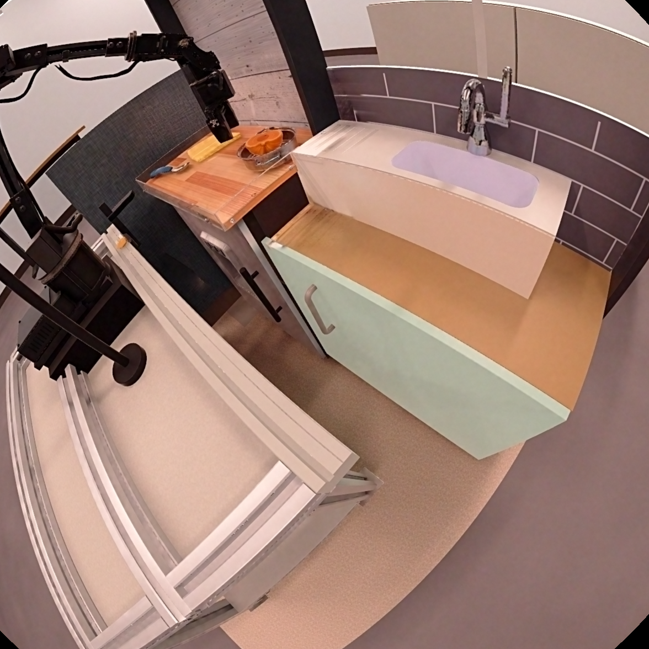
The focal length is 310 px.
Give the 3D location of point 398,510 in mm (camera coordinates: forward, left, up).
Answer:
(577, -164, -409)

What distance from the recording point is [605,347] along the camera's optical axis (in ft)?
1.951

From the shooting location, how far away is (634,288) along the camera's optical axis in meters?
0.627

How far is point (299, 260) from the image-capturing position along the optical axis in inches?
15.87

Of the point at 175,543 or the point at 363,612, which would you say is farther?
the point at 363,612

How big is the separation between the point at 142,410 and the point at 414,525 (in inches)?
22.98

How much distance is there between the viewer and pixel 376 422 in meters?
0.694

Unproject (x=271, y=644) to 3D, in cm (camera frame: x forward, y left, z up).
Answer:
(44.3, 12.0, -78.3)

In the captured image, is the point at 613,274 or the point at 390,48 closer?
the point at 613,274

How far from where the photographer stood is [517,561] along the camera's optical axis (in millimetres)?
433

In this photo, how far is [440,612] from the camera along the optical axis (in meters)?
0.422

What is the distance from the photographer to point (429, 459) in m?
0.617

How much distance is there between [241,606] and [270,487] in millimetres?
445

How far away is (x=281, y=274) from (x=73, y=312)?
343mm

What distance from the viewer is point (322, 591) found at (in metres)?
0.510

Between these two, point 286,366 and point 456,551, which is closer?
point 456,551

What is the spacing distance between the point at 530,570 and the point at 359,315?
693 millimetres
